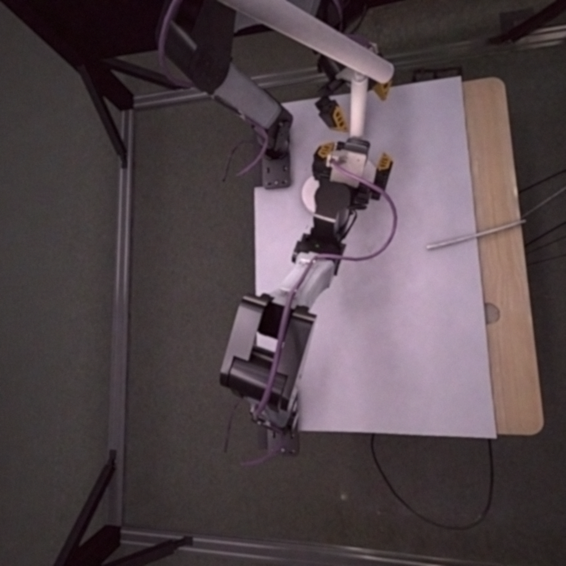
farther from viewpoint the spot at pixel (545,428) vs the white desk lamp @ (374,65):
The spot at pixel (545,428)
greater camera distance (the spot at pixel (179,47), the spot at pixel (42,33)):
The spot at pixel (42,33)
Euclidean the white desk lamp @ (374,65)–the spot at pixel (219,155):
1.28m
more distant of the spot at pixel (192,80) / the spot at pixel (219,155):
The spot at pixel (219,155)
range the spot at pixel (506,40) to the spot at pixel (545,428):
1.51m
